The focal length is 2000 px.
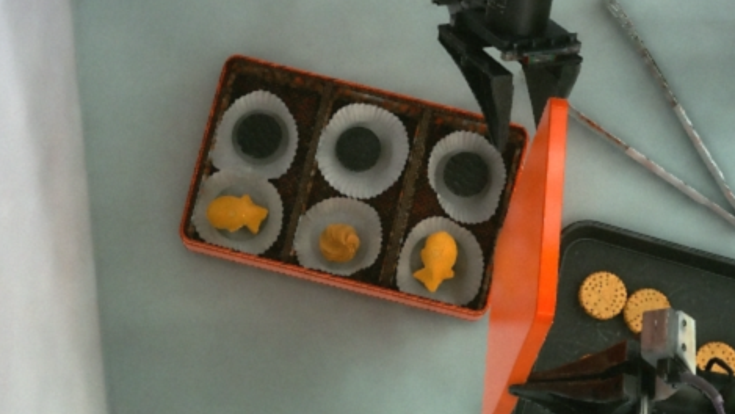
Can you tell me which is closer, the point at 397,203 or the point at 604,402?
the point at 604,402

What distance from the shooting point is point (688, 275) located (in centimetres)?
206.1

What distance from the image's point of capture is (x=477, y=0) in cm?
182.9

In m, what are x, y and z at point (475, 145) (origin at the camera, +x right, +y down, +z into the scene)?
(0.112, -0.064, 2.068)

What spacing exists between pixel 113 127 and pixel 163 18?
0.416 ft

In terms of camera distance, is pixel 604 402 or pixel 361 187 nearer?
pixel 604 402

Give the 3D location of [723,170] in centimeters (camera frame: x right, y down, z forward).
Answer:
(37.1, -3.8, 208.2)

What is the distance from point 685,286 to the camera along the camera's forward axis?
2.06 metres

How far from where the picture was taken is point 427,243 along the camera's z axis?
6.693 ft

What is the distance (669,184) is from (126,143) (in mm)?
564

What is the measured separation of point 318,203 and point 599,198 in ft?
0.96

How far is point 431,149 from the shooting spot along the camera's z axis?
6.803 feet

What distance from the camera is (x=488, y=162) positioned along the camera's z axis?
207.2cm

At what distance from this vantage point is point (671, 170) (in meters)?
2.08

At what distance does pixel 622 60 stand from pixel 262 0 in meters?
0.38

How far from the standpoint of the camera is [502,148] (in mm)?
1791
